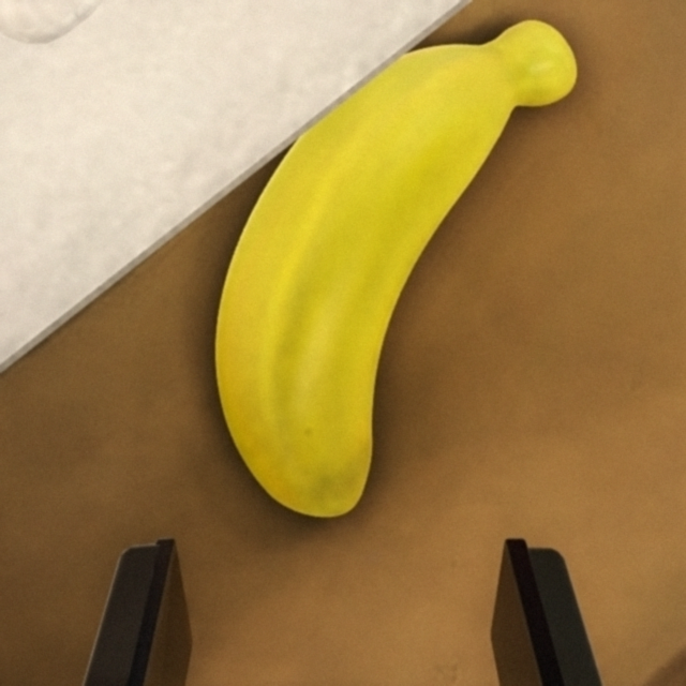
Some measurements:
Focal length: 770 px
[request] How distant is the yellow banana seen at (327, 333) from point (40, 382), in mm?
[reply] Around 62 millimeters
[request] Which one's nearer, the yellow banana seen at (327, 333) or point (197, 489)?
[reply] The yellow banana seen at (327, 333)
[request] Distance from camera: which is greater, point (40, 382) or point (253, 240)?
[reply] Point (40, 382)
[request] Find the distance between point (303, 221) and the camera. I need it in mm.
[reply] Around 118 millimeters
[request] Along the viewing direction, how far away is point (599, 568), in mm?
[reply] Around 156 millimeters
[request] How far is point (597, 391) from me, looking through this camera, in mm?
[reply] Around 156 millimeters
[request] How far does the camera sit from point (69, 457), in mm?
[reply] Around 147 millimeters
